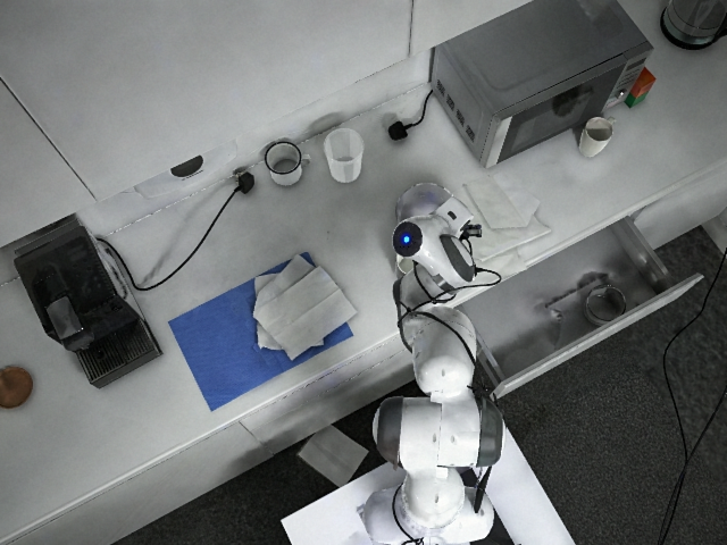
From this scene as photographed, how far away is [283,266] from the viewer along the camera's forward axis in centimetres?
192.9

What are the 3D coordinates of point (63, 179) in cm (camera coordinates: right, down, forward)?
(-46.6, -14.3, 119.4)

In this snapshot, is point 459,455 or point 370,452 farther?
point 370,452

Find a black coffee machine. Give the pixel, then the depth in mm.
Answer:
[73, 270], 1675 mm

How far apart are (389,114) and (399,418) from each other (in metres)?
1.067

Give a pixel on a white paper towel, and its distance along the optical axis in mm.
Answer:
(297,316), 1870 mm

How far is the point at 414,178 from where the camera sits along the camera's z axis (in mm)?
2010

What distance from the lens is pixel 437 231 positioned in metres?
1.549

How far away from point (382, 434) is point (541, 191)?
98.5 cm

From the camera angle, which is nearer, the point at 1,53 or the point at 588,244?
the point at 1,53

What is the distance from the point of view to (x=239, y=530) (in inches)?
101.19

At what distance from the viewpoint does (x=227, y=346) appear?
1.862 m

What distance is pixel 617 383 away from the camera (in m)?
2.722

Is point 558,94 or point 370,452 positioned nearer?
point 558,94

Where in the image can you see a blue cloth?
(216, 355)

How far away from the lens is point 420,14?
128.1 centimetres

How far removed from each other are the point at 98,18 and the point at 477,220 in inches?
47.37

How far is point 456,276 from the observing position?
1.516 m

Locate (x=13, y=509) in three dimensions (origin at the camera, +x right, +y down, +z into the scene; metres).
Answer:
(-0.792, 0.535, 1.742)

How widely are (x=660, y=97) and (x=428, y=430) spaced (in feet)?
4.340
